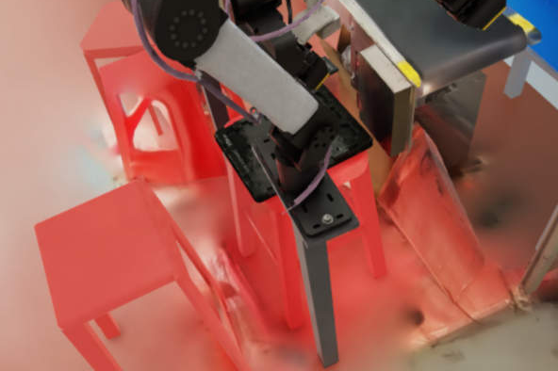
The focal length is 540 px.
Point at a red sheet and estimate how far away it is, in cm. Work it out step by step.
Location: (405, 199)
Opposite edges: (396, 159), (479, 271)
Size in pixels = √((479 - 396)² + (271 - 159)²) = 139 px
True size ≈ 37.5 cm
Distance from the camera = focal length × true size / size in pixels = 540 × 37.5 / 139 = 145.7 cm
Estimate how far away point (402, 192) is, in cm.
147.2
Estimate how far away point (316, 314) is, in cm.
113.0
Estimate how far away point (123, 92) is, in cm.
151.2
